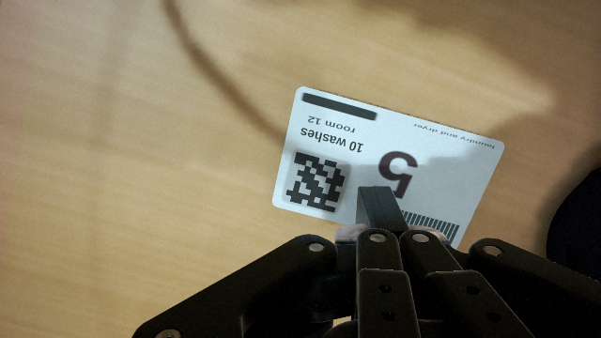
The range from the camera to the surface at (186, 157) is 187 mm.
From where the picture was taken, the surface at (312, 186) is about 190 mm away.
From the look of it, the surface at (560, 213) is 193 mm from the camera.
